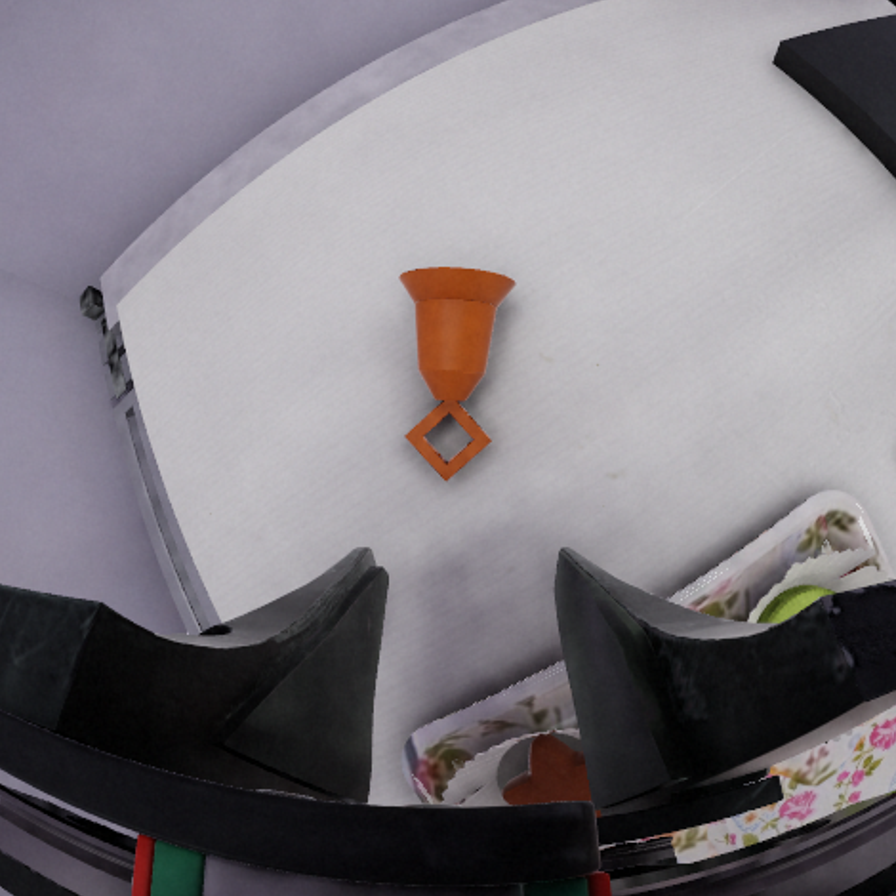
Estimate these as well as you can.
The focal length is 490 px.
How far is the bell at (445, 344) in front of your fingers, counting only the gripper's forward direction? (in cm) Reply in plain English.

Counting only the direction the gripper points, the bell at (445, 344) is ahead of the jaw tips by 6.9 cm.

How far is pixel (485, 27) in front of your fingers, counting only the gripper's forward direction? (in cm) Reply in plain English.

Counting only the direction the gripper points, pixel (485, 27) is ahead of the jaw tips by 27.5 cm.

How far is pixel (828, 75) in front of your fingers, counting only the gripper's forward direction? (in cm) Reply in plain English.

Counting only the direction the gripper points, pixel (828, 75) is ahead of the jaw tips by 18.3 cm.

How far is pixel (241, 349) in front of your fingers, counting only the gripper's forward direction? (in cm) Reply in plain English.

Counting only the direction the gripper points, pixel (241, 349) is ahead of the jaw tips by 11.7 cm.

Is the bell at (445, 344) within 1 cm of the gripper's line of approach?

No.

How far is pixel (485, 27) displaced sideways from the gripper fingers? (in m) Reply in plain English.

The off-center distance of pixel (485, 27) from the gripper centerline is 0.017 m right.

